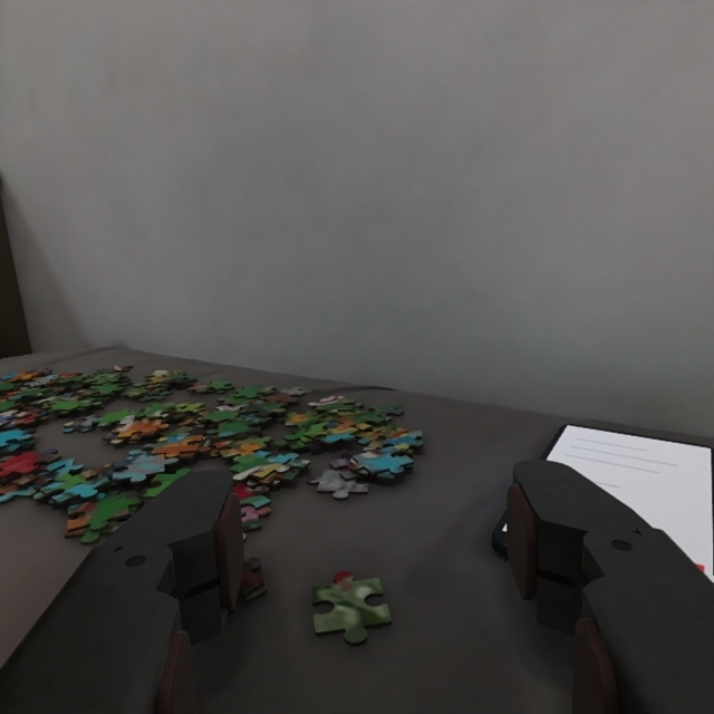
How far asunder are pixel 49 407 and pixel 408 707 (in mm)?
366

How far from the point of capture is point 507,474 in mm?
292

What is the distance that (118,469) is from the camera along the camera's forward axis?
0.302m

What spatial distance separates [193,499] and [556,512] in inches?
4.37

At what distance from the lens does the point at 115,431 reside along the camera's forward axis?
0.362 metres

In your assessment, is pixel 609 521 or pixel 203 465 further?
pixel 203 465

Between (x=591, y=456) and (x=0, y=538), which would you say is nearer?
(x=0, y=538)

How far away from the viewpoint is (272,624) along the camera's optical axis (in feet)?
0.626

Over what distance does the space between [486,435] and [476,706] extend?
20.2 cm

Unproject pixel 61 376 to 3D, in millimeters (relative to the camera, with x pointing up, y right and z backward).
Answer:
(-18, -278, -496)

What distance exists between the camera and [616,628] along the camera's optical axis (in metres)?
0.103

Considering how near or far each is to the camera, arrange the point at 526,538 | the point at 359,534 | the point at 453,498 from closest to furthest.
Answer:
the point at 526,538 → the point at 359,534 → the point at 453,498

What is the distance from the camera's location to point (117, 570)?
0.420ft

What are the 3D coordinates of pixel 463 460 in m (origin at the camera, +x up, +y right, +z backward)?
(-0.061, 0.063, -0.312)

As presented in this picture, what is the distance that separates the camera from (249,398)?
0.419 metres

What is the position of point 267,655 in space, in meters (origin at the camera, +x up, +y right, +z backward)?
(-0.100, -0.030, -0.177)

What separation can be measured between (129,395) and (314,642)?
0.323 meters

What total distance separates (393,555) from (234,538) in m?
0.085

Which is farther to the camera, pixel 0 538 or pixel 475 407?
pixel 475 407

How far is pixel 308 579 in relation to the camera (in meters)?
0.214

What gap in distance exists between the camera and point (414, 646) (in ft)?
0.585

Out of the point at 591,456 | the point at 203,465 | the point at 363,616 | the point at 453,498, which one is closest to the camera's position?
the point at 363,616

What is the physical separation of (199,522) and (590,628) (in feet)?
0.343
